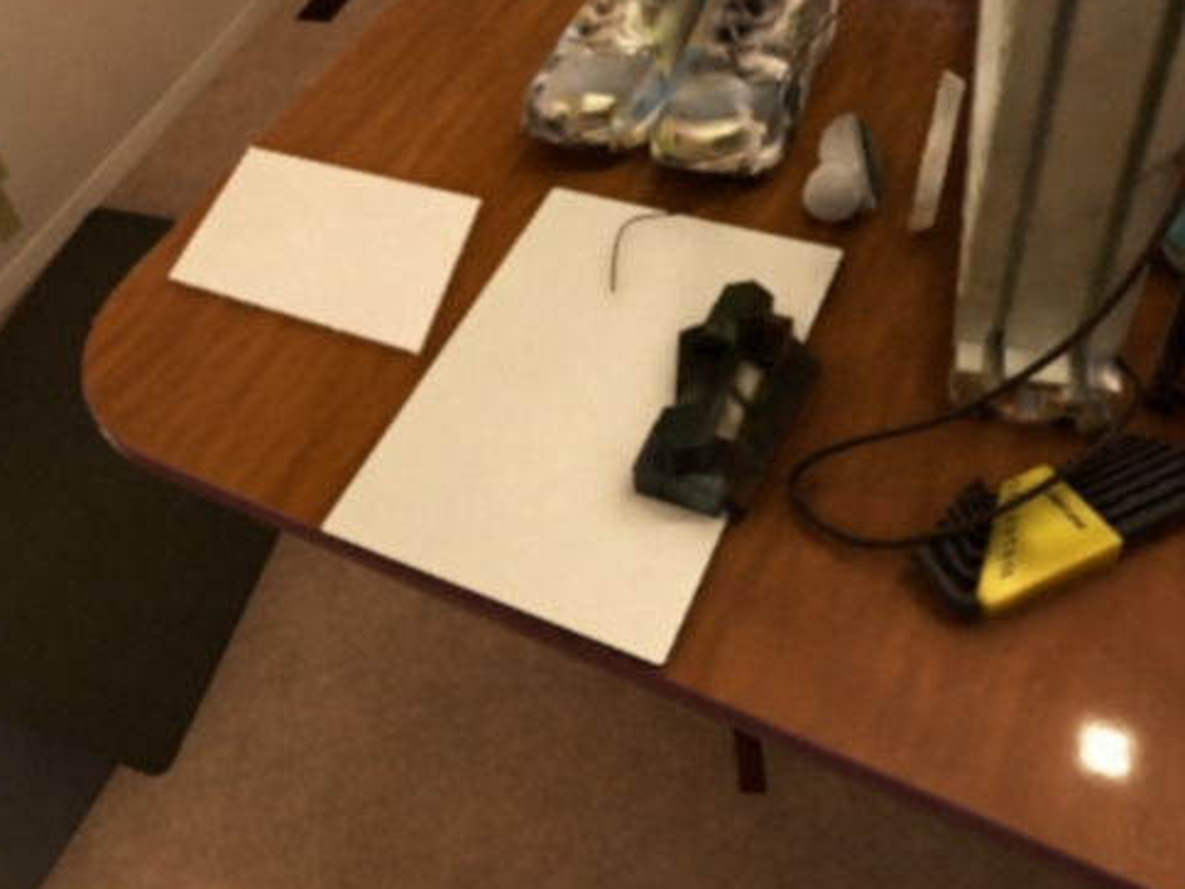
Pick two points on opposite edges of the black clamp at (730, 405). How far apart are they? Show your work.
Physical span ≈ 7.2 cm
Edge pixels: (675, 376), (788, 436)
Span in pixels = sqrt((788 - 675)^2 + (436 - 376)^2) = 128 px
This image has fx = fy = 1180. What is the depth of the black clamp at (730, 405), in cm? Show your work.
Distance = focal length * physical span / span in pixels = 1180 * 7.2 / 128 = 66.4 cm
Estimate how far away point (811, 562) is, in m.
0.59
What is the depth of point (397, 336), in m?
0.75
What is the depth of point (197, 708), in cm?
143.9
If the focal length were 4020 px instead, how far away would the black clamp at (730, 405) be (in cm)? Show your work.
Distance = focal length * physical span / span in pixels = 4020 * 7.2 / 128 = 226.1 cm
